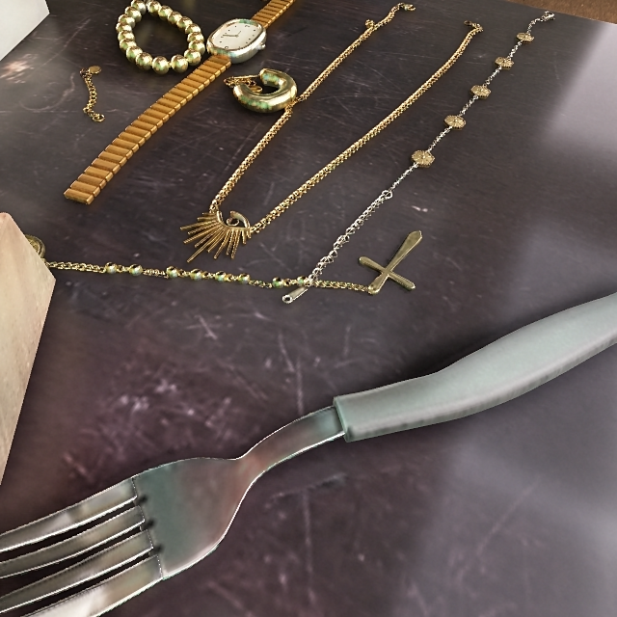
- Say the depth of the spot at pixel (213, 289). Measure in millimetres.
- approx. 140 millimetres
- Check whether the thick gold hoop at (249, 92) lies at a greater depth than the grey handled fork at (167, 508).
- yes
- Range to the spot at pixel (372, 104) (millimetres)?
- approx. 195 millimetres
